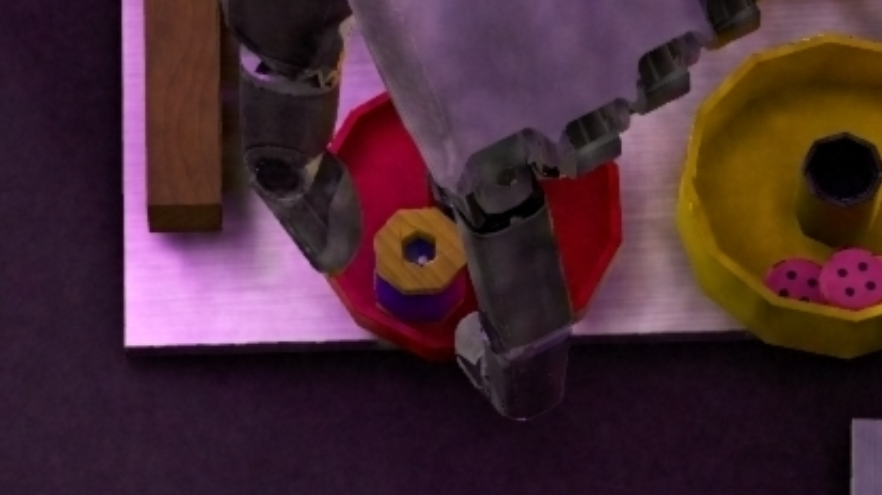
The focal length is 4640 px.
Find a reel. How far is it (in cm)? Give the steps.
Pixel: (432, 231)
Endpoints: (419, 209), (419, 326)
Size in pixels = 326 - 209 = 117 px
Real size ≈ 2.9 cm
Distance = focal length * real size / size in pixels = 4640 * 2.9 / 117 = 115.0 cm
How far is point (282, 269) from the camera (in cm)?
112.1
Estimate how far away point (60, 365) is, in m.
1.12
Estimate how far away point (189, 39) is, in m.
1.13
